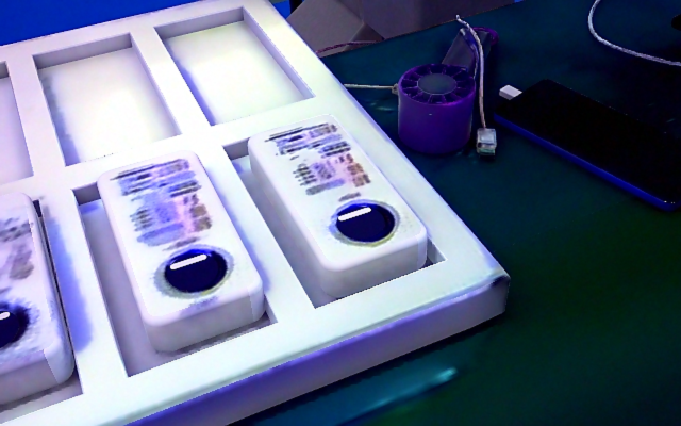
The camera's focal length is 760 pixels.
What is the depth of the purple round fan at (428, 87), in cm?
56.8
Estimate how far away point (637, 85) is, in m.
0.649
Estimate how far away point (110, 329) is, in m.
0.425
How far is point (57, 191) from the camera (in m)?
0.520
